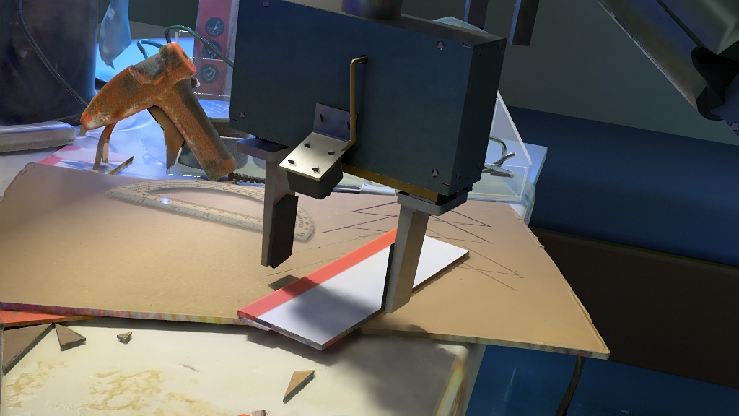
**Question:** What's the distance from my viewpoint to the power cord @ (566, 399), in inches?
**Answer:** 34.0

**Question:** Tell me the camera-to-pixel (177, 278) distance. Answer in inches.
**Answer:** 24.9

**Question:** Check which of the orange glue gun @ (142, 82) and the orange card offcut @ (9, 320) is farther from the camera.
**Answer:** orange glue gun

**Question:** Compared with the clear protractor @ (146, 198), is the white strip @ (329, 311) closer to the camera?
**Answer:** Yes.

